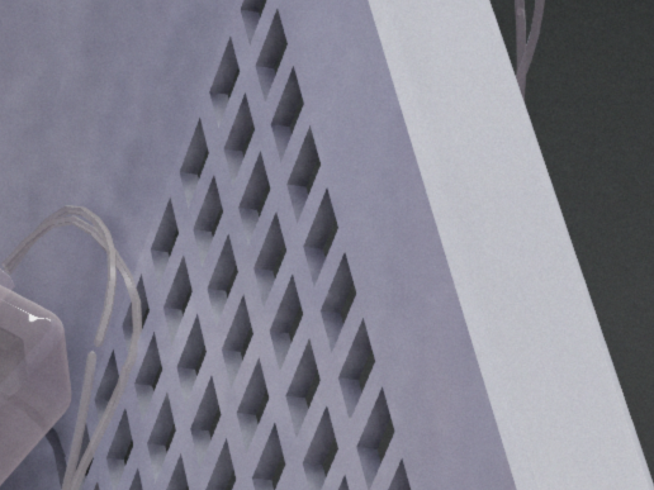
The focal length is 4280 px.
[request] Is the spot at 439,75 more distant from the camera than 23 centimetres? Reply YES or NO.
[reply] YES.
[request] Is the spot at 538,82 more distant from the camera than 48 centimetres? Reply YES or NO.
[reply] YES.
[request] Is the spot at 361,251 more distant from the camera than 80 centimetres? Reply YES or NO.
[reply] NO.
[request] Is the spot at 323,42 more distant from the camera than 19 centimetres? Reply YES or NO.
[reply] YES.
